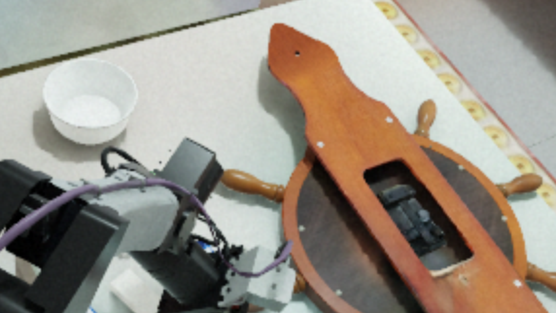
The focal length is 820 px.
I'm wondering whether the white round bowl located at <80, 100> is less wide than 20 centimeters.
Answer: yes
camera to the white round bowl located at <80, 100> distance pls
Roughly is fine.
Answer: about 113 centimeters
